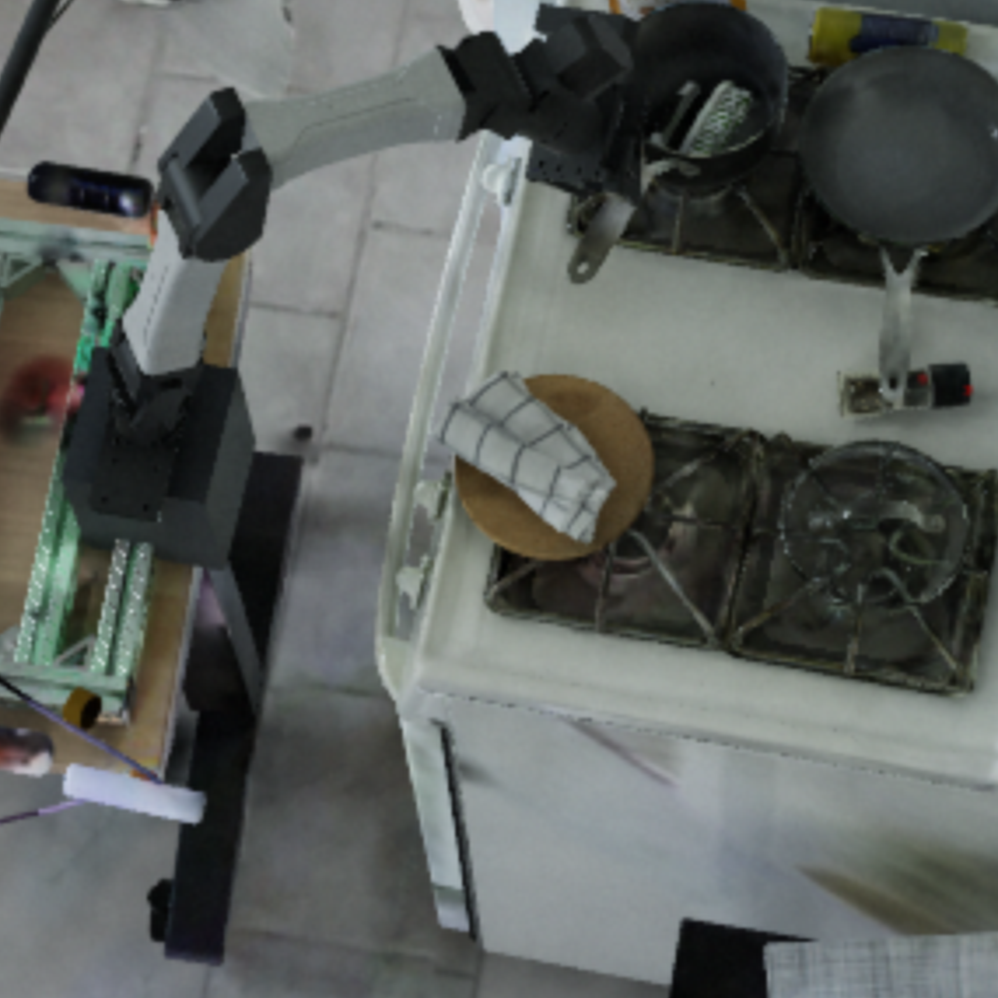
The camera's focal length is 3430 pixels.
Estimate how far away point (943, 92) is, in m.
3.226
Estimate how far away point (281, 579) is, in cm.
400.3
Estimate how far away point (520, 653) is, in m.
3.102
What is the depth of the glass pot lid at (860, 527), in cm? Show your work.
Actual size ≈ 17.0 cm
Opposite edges: (777, 527), (969, 527)
Apparent size = 969 − 777 = 192 px
Distance = focal length × actual size ÷ apparent size = 3430 × 17.0 ÷ 192 = 303.7 cm
